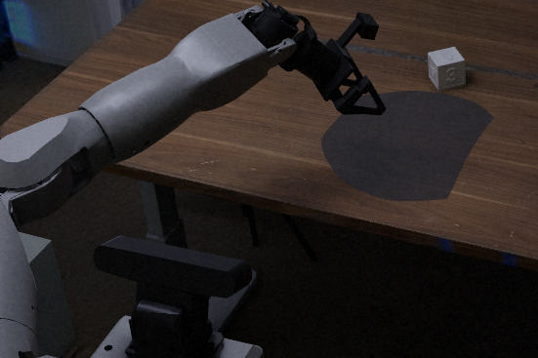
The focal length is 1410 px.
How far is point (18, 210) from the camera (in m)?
1.913
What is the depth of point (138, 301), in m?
1.549
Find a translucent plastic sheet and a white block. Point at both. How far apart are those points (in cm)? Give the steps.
Translucent plastic sheet: pixel (384, 153), depth ≈ 231.9 cm
White block: pixel (449, 71), depth ≈ 244.4 cm
Difference in the image plane ≈ 18.6 cm
Depth difference = 244.4 - 231.9 = 12.5 cm
Distance = √(difference in the image plane² + depth difference²) = √(18.6² + 12.5²) = 22.4 cm
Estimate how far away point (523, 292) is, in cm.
332.4
